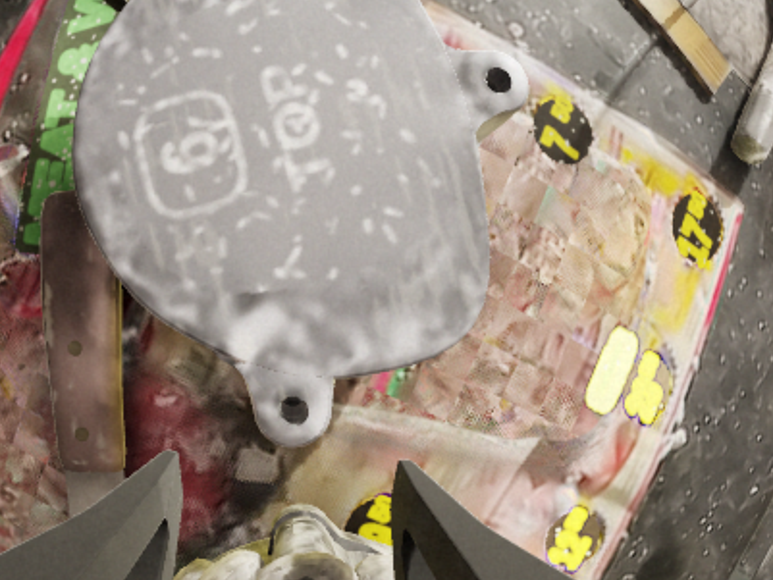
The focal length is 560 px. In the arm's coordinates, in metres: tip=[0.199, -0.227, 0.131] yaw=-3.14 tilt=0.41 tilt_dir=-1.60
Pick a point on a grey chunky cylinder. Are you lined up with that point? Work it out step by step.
Grey chunky cylinder: at (351, 191)
Spot straight below the gripper: (286, 417)
Gap right in the image ≈ 0.011 m
Gap up in the image ≈ 0.061 m
Image right, in the arm's axes = (cos(yaw), sin(yaw)) = (cos(-3.14), sin(-3.14)) = (-1.000, -0.002)
Image up, in the arm's axes = (-sin(yaw), cos(yaw)) = (0.002, -1.000)
Move = gap right * image right + gap up * image up = 0.011 * (-1.000, -0.002) + 0.061 * (0.002, -1.000) = (-0.011, -0.061) m
Target = tip + move = (0.199, -0.227) + (-0.011, -0.061) = (0.188, -0.288) m
Distance to move = sqrt((-0.011)^2 + (-0.061)^2) = 0.062 m
Lined up (within 0.02 m)? 0.062 >= 0.02, so no
